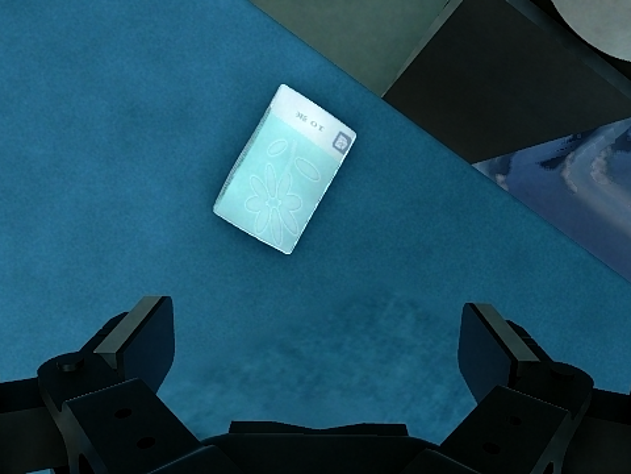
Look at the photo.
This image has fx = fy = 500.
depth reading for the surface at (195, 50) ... 0.296 m
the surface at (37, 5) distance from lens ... 0.289 m
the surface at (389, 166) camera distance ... 0.307 m
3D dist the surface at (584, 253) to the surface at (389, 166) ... 0.140 m
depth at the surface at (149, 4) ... 0.293 m
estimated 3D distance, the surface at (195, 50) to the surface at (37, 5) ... 0.091 m
